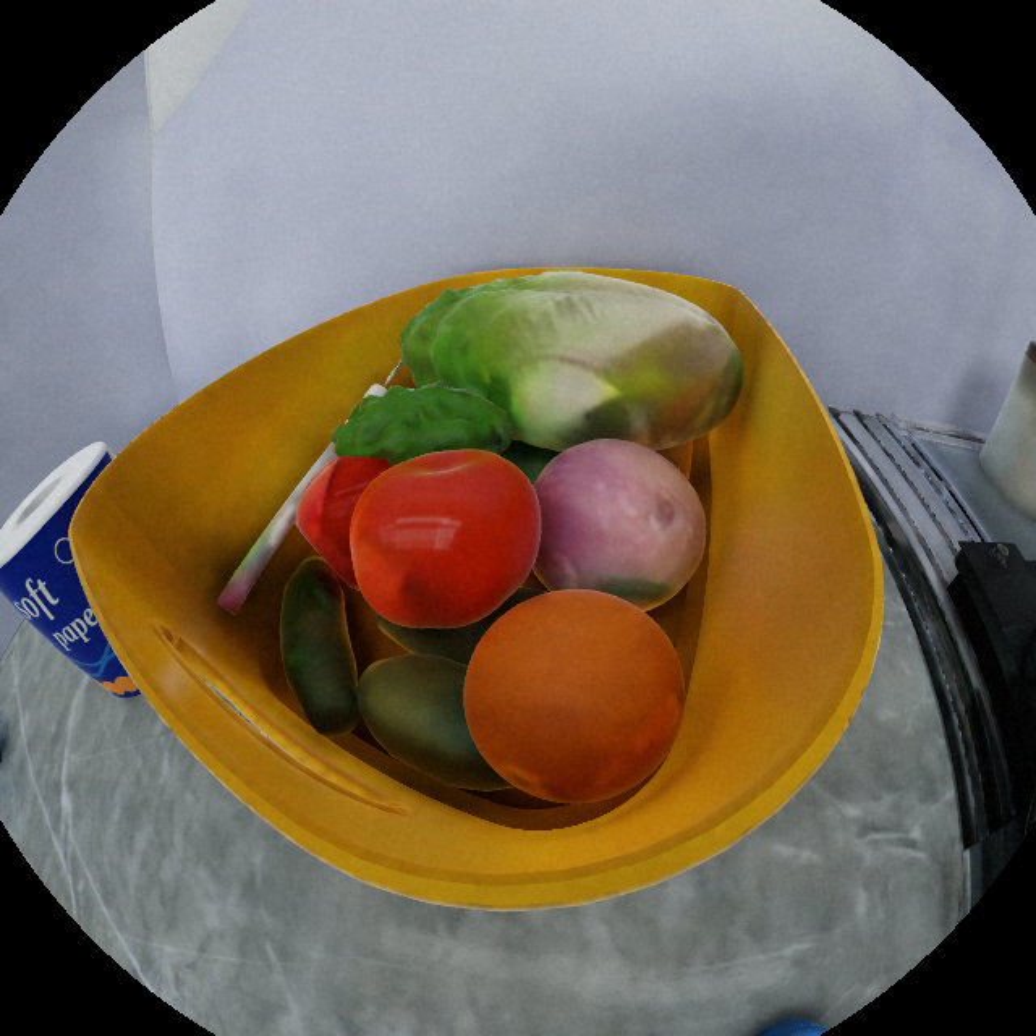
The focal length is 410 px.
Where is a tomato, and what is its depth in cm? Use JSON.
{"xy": [465, 509], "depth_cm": 10.7}
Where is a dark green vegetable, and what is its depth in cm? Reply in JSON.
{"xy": [311, 599], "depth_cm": 15.1}
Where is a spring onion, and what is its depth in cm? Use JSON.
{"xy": [284, 515], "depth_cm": 15.9}
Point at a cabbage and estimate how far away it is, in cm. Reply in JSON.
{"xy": [638, 389], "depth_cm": 14.6}
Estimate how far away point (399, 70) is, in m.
0.19
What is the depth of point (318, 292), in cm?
32.8
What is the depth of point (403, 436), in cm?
15.5
